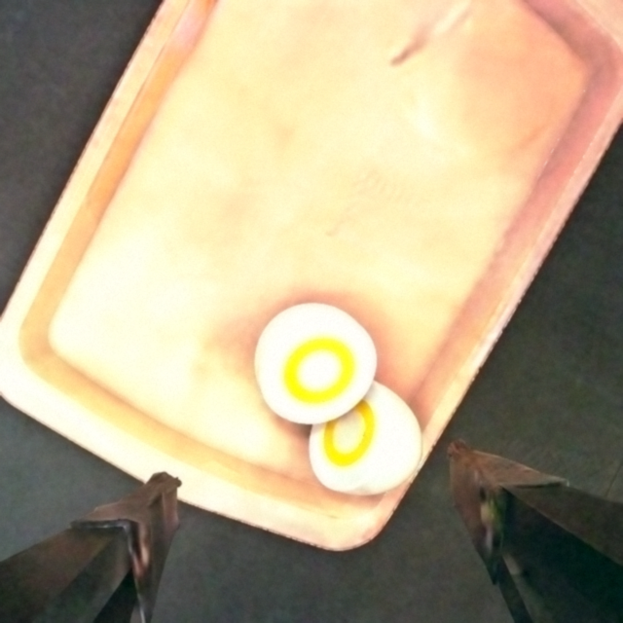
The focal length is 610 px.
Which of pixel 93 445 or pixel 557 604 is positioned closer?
pixel 557 604

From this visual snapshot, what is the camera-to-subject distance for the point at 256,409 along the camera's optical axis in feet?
0.721

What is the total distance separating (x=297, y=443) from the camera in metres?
0.224

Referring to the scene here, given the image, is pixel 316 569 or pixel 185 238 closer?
pixel 185 238

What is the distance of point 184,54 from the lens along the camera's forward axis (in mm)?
198

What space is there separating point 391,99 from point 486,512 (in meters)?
0.143

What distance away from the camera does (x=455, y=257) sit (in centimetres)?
22.3

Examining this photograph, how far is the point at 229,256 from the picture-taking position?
0.210 m

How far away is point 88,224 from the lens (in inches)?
7.80

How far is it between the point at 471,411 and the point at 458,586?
73mm

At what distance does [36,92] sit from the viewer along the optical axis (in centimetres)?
19.7

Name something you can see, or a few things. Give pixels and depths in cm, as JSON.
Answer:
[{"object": "white egg", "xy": [306, 384], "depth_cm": 19.4}]

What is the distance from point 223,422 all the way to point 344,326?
0.062m

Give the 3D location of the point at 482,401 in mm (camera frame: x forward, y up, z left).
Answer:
(236, -35, -66)

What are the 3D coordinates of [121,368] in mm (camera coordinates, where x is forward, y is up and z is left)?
(211, -20, 66)

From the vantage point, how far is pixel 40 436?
8.39 inches

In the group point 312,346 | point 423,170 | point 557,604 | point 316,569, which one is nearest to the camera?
point 557,604

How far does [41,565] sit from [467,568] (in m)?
0.194
